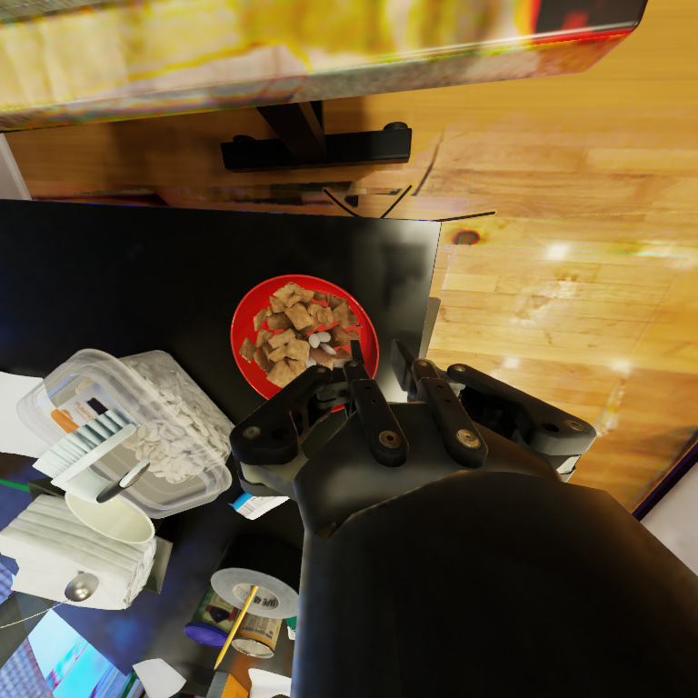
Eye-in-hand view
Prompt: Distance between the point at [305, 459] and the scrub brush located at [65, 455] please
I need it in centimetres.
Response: about 23.4 cm

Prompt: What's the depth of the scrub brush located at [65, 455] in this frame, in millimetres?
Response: about 177 mm

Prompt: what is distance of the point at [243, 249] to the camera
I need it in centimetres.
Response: about 19.6 cm

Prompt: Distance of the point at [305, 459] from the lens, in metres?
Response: about 0.079 m

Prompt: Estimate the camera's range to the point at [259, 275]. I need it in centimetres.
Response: about 20.3 cm

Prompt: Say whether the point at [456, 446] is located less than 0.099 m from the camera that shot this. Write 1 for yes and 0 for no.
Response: 1

